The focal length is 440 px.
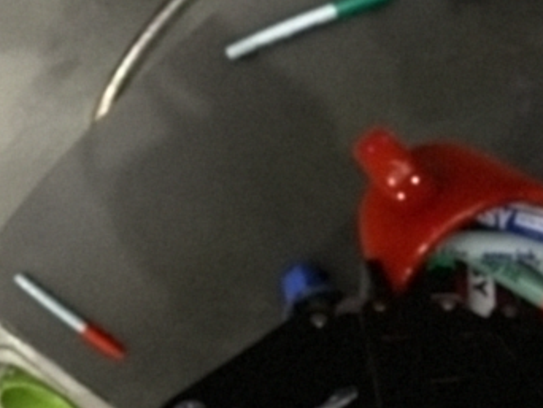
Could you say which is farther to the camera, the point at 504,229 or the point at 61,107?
the point at 61,107

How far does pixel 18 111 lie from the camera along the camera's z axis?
1.15 meters

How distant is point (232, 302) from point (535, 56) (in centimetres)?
38.4

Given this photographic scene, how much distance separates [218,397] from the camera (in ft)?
0.28

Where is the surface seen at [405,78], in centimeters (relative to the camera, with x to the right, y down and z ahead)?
(11.3, -10.8, 35.1)

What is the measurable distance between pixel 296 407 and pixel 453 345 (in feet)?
0.15

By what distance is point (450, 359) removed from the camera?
0.10m

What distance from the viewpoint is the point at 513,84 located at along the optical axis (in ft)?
1.17

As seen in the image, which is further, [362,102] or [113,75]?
[113,75]

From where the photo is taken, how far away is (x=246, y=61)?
0.34 m

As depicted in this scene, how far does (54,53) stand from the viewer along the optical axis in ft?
3.59

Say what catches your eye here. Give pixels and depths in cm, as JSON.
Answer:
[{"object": "red cup", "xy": [442, 175], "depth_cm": 15.8}, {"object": "white marker", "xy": [539, 218], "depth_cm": 13.3}]

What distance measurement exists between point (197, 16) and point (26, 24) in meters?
0.50

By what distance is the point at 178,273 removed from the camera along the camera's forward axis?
411 millimetres

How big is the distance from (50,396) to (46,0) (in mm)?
1013

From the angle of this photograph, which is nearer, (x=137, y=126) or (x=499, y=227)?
(x=499, y=227)

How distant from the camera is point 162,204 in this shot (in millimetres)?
381

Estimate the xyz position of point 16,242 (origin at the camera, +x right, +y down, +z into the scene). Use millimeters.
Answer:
(-253, 35, 384)
